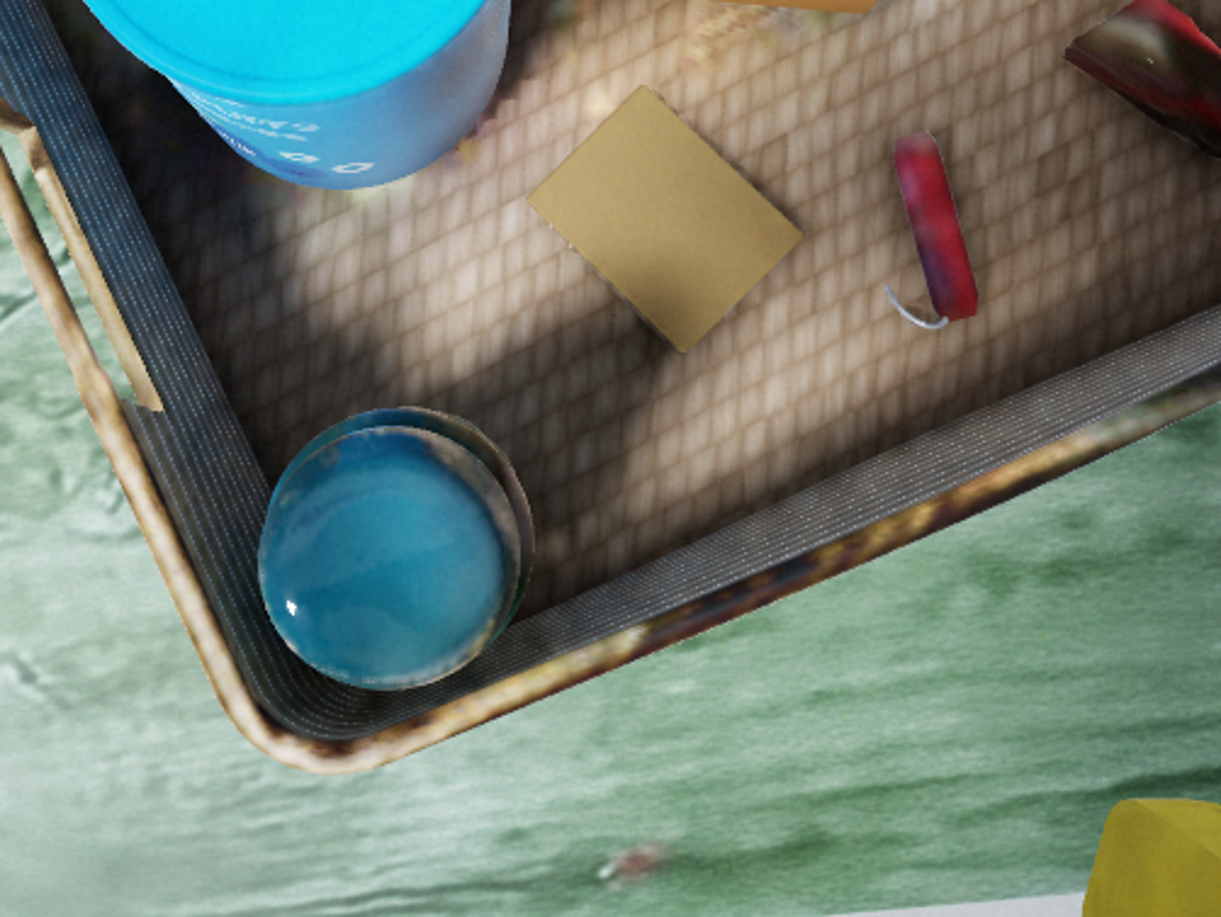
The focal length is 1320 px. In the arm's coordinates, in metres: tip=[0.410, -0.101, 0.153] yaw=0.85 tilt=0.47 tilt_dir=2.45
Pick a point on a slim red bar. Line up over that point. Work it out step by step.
Slim red bar: pixel (923, 166)
Spot straight below the gripper: (459, 594)
Error right in the picture ≈ 0.129 m
Error up in the picture ≈ 0.104 m
Picture right, in the arm's axes = (cos(yaw), sin(yaw)) = (cos(0.85), sin(0.85)) = (0.660, 0.751)
Picture up, in the arm's axes = (-sin(yaw), cos(yaw)) = (-0.751, 0.660)
Move = error right · picture right + error up · picture up = 0.129 · (0.660, 0.751) + 0.104 · (-0.751, 0.660) = (0.007, 0.166) m
New position = tip + move = (0.410, -0.101) + (0.007, 0.166) = (0.417, 0.065) m
Length of the move = √(0.007² + 0.166²) = 0.166 m
Already lined up (within 0.02 m)? 0.166 ≥ 0.02, so no
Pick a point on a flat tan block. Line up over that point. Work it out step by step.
Flat tan block: pixel (699, 207)
Spot straight below the gripper: (459, 594)
Error right in the picture ≈ 0.066 m
Error up in the picture ≈ 0.091 m
Picture right, in the arm's axes = (cos(yaw), sin(yaw)) = (cos(0.85), sin(0.85)) = (0.660, 0.751)
Picture up, in the arm's axes = (-sin(yaw), cos(yaw)) = (-0.751, 0.660)
Move = error right · picture right + error up · picture up = 0.066 · (0.660, 0.751) + 0.091 · (-0.751, 0.660) = (-0.025, 0.110) m
New position = tip + move = (0.410, -0.101) + (-0.025, 0.110) = (0.385, 0.009) m
Length of the move = √((-0.025)² + 0.110²) = 0.113 m
Already lined up (within 0.02 m)? 0.113 ≥ 0.02, so no
